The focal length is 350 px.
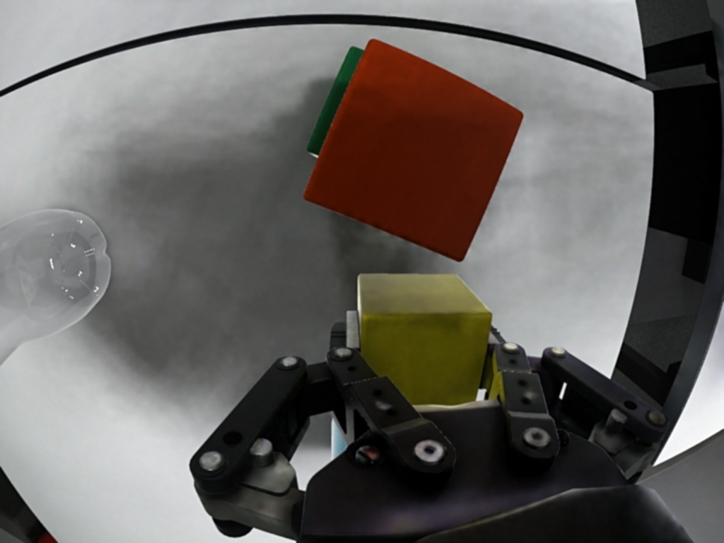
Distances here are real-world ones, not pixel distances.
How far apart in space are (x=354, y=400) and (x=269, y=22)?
0.669ft

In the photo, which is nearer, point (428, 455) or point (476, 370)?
point (428, 455)

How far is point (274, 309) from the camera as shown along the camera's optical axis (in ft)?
0.673

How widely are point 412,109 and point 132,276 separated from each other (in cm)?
20.0

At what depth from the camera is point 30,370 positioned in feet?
0.684

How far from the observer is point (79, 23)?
0.139 m

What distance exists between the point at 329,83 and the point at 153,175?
0.116m

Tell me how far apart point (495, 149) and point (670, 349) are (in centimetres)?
184.1

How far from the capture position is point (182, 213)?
0.185 metres

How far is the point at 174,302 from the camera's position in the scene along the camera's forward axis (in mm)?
200

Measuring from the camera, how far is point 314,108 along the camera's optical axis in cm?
17.4

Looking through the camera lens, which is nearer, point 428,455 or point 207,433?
point 428,455

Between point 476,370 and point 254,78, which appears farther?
point 254,78

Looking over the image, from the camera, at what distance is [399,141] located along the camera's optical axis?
8.8cm

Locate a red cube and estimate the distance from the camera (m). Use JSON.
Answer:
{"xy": [420, 125], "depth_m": 0.087}

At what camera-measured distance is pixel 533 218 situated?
199mm

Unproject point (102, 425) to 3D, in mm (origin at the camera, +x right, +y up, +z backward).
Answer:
(-229, -136, -226)

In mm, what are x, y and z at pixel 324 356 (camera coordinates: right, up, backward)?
(-24, -54, -216)
